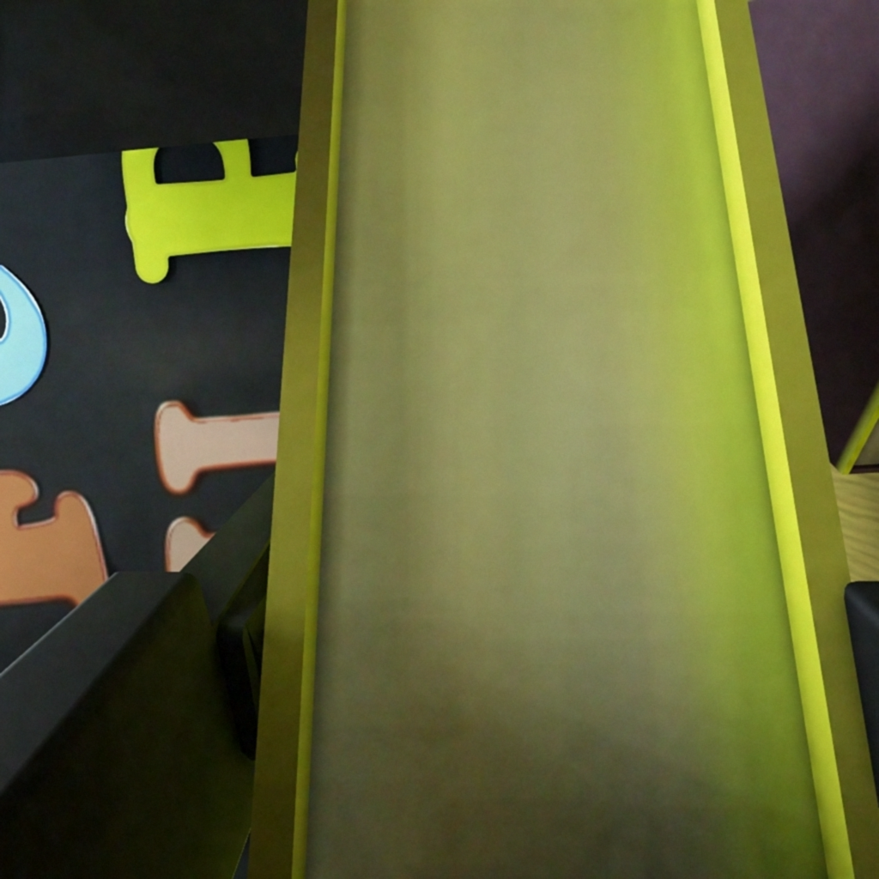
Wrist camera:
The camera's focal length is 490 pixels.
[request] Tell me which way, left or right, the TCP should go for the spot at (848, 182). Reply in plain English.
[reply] To reach the spot at (848, 182), the hand has to go right.
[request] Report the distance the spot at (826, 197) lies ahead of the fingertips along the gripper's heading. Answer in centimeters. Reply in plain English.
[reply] The axial distance from the jaws to the spot at (826, 197) is 16.6 cm.
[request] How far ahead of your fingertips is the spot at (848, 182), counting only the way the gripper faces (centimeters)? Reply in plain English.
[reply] In the gripper's forward direction, the gap from the tips to the spot at (848, 182) measures 15.5 cm.
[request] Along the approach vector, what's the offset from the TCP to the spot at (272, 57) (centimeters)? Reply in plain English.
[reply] In the gripper's forward direction, the gap from the tips to the spot at (272, 57) measures 38.3 cm.
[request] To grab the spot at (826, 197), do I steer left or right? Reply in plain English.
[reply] To center on the spot at (826, 197), the arm must translate right.
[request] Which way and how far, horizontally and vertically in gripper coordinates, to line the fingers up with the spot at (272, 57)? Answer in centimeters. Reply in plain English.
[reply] Aligning the claw with the spot at (272, 57) in gripper coordinates takes 15.5 cm to the left and 15.3 cm up.
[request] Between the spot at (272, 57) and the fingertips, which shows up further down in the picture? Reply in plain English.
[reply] In the picture, the fingertips appear further down.
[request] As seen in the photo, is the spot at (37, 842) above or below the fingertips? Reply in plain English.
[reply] The spot at (37, 842) appears below the fingertips in the photo.
